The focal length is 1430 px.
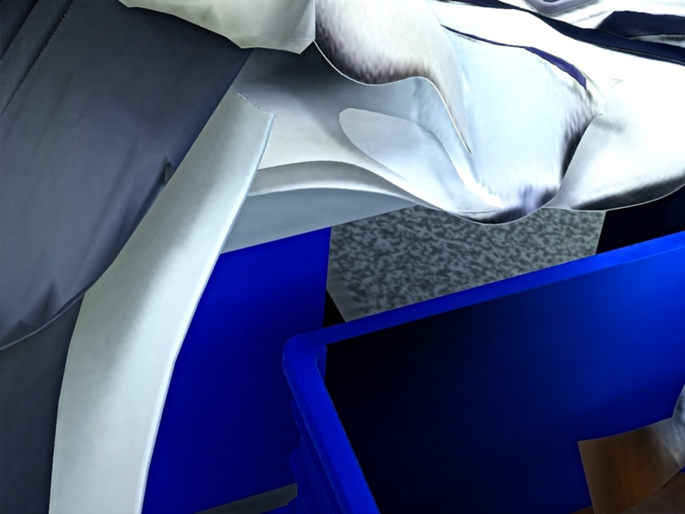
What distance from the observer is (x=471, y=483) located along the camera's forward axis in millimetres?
1481

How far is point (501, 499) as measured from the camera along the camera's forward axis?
1.527 m

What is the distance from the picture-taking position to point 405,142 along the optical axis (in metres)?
0.903

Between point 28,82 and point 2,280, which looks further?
point 28,82

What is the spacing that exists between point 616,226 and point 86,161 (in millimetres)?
1180

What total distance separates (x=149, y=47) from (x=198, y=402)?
0.893 m

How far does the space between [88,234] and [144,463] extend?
9.6 centimetres

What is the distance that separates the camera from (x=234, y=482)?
5.208ft

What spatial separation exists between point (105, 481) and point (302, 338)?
2.182 ft

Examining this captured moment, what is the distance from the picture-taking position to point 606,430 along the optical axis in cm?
151.7

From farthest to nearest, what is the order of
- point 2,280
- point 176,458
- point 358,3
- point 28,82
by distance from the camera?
point 176,458, point 358,3, point 28,82, point 2,280

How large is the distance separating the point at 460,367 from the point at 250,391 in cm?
26.5

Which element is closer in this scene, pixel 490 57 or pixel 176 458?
pixel 490 57

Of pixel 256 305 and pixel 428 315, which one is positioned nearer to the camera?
pixel 428 315

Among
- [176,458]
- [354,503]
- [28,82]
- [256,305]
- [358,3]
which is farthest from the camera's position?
[176,458]

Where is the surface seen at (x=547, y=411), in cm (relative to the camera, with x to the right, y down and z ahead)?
(20.8, 15.7, 144.8)

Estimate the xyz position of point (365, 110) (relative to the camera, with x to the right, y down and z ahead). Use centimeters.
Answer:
(1.5, -9.6, 92.8)

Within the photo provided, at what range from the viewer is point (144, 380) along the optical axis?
0.565 meters

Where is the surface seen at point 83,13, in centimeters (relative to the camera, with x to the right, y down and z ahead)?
(-11.3, -10.6, 62.4)

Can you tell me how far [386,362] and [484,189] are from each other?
1.404 feet

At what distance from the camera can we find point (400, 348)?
127.3 cm

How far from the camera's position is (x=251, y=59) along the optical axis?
3.112 ft

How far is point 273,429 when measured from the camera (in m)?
1.551
